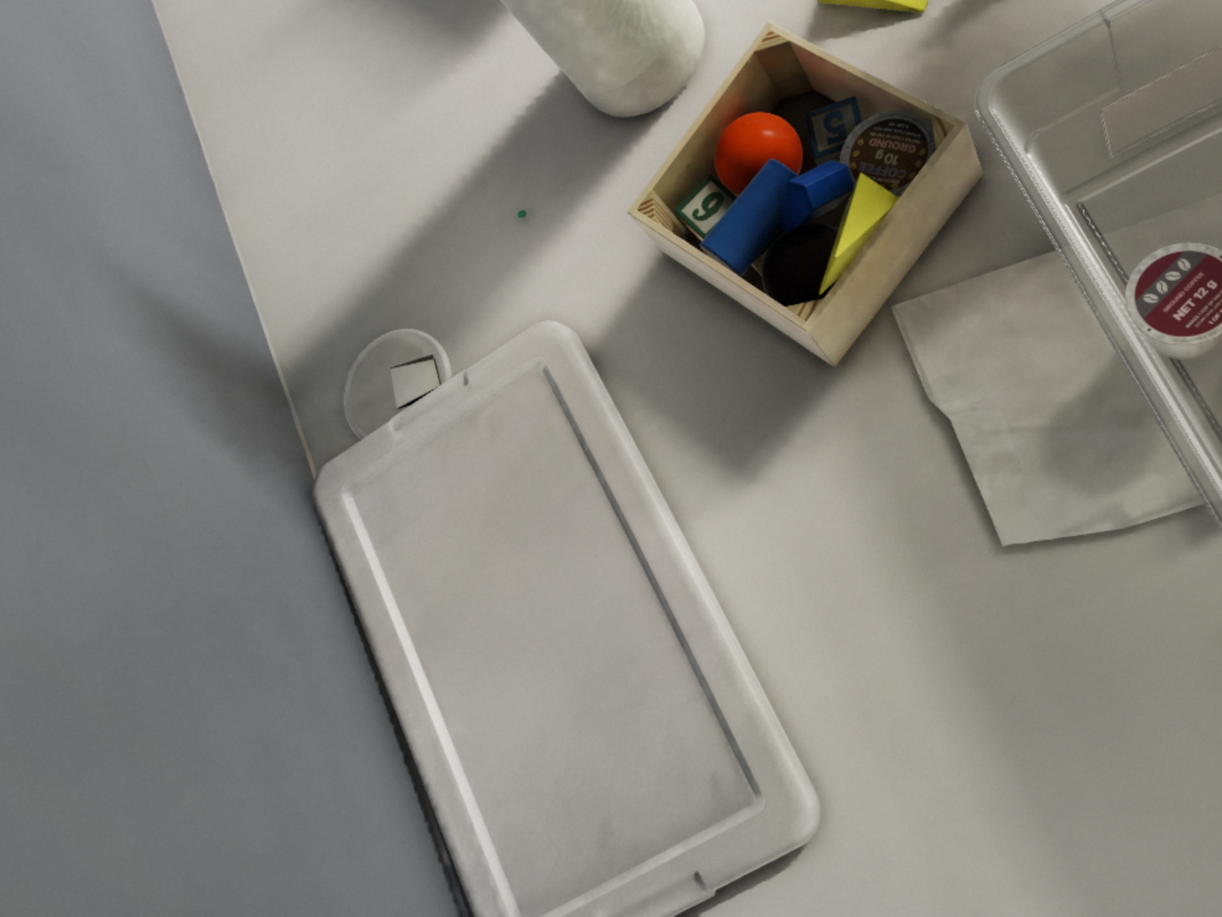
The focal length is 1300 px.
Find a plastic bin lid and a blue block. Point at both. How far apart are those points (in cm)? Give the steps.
Plastic bin lid: pixel (594, 593), depth ≈ 73.9 cm
Blue block: pixel (830, 184), depth ≈ 67.9 cm
Gap across the image ≈ 25.2 cm
Depth gap = 73.9 − 67.9 = 6.0 cm
Distance = √(gap across the image² + depth gap²) = √(25.2² + 6.0²) = 25.9 cm
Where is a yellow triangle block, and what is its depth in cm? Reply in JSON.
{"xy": [861, 211], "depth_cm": 66.1}
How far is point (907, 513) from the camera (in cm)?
68.2
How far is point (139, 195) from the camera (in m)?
0.856
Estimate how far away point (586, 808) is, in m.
0.708
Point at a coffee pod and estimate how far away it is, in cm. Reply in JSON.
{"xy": [1187, 326], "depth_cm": 59.7}
